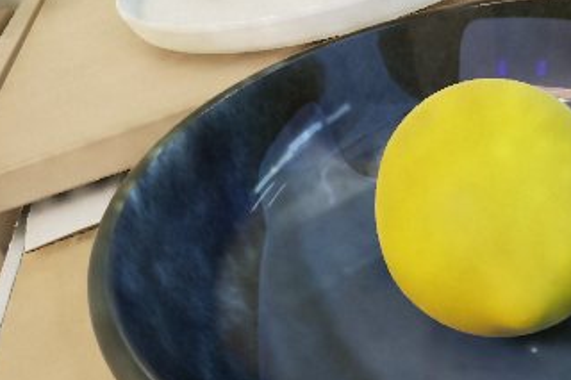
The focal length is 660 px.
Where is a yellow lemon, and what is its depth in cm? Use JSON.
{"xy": [495, 163], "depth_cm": 14.3}
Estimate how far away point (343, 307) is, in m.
0.205
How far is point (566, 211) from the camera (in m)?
0.142
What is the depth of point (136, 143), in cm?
29.5
